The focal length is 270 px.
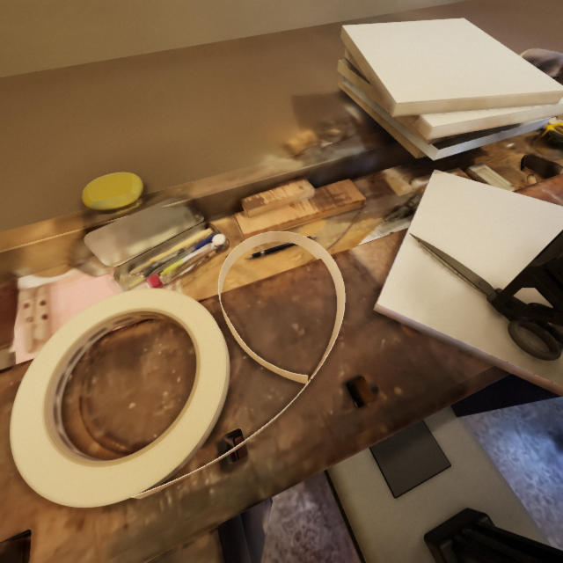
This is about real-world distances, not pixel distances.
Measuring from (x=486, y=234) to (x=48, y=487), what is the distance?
57.0cm

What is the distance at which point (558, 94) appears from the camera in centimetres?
38.0

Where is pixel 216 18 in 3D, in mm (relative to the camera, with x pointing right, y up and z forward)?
(-200, 811, 834)

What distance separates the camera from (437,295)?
1.092 ft

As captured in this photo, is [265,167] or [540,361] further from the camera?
[265,167]

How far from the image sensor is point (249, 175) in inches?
19.21

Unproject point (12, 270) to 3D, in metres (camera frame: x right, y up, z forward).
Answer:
(-0.431, 0.018, 0.432)

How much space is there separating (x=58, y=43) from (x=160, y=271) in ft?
2.71

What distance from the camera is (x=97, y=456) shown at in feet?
0.86

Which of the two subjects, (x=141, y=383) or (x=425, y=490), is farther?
(x=425, y=490)

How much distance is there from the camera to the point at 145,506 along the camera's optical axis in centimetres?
24.3

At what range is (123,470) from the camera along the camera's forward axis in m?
0.24

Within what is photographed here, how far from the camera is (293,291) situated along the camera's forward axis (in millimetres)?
359

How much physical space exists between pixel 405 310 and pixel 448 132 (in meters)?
0.26

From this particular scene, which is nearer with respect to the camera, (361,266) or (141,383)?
(141,383)

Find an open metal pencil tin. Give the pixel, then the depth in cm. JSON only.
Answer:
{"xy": [153, 221], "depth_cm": 44.5}

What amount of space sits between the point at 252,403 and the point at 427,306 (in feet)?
0.76

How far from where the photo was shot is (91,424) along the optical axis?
0.913 ft
